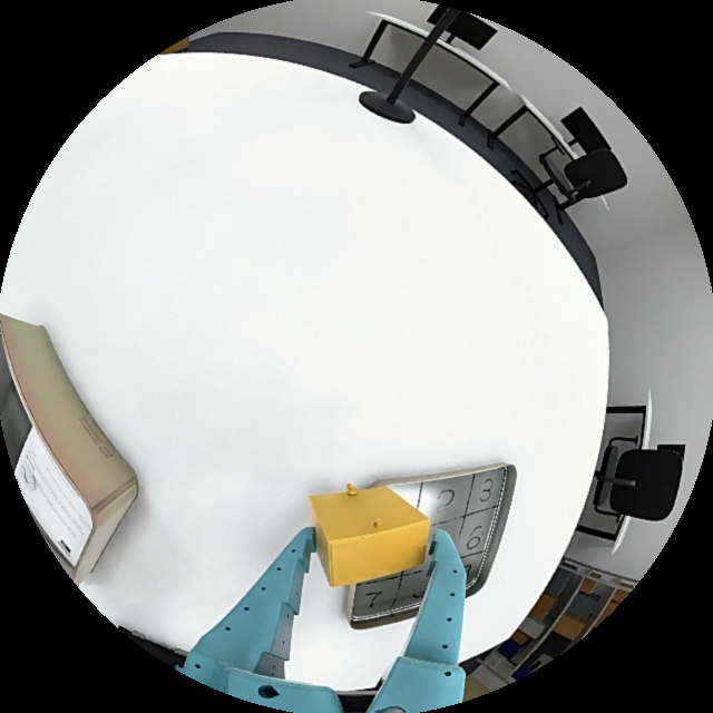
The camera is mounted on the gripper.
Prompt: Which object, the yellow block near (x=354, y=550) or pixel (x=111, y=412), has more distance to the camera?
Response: pixel (x=111, y=412)

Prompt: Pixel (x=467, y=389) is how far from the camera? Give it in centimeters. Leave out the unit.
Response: 21

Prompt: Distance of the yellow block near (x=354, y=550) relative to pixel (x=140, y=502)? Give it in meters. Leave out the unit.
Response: 0.17

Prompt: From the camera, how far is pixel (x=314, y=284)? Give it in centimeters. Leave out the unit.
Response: 17

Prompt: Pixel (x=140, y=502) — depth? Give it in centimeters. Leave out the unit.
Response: 11

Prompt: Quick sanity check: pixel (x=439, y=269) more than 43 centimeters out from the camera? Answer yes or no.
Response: no

